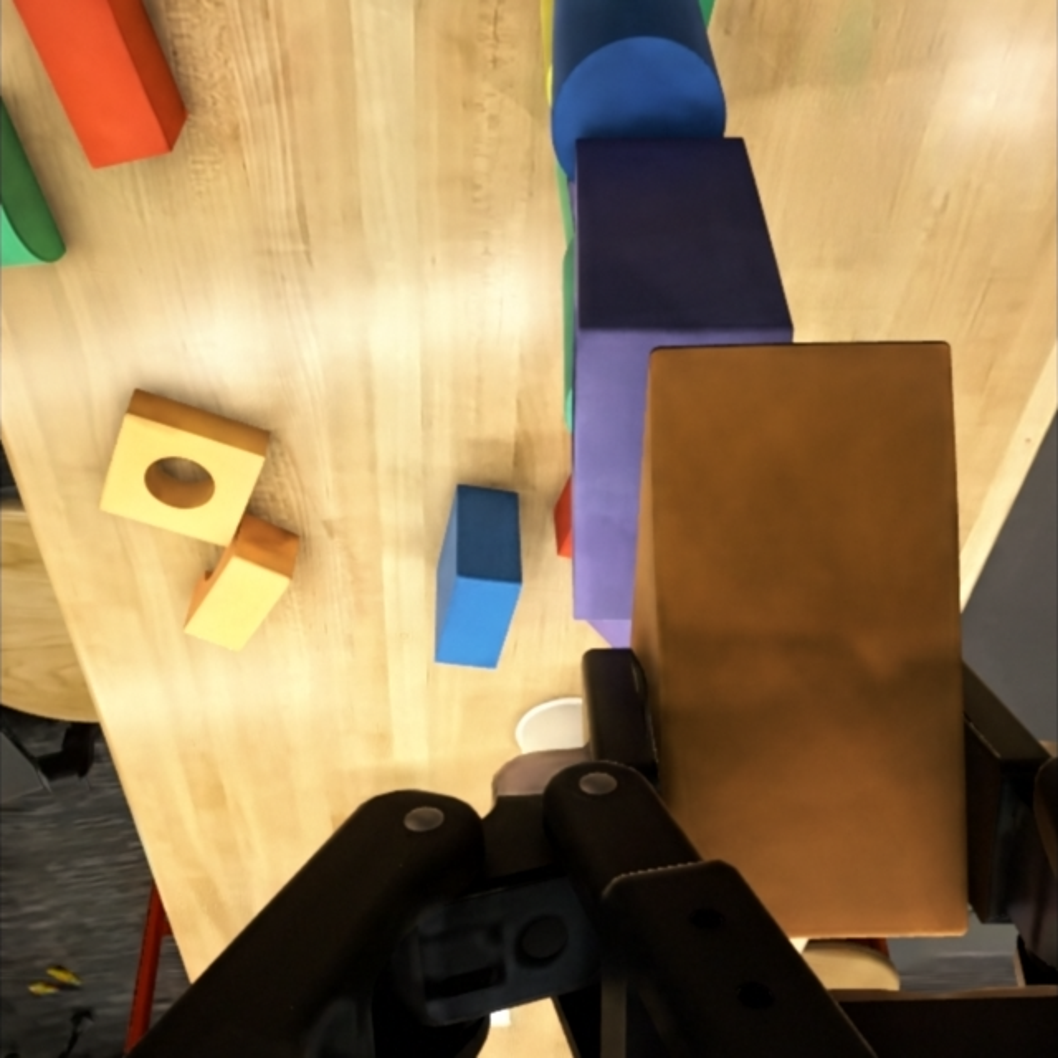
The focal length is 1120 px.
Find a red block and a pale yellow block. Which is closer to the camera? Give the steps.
Red block: pixel (118, 45), depth ≈ 44.3 cm
Pale yellow block: pixel (126, 495), depth ≈ 62.4 cm
Comparison: 44.3 < 62.4
Answer: red block
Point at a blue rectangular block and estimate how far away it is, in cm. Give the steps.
Position in the image: (471, 627)
Edges: (469, 665), (489, 487)
Apparent span = √((489 - 469)² + (665 - 487)²) = 179 px
Actual span ≈ 10.5 cm
Distance = focal length × actual span / apparent span = 1120 × 10.5 / 179 = 65.7 cm
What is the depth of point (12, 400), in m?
0.61
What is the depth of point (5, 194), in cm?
49.0
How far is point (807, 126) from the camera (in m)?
0.52
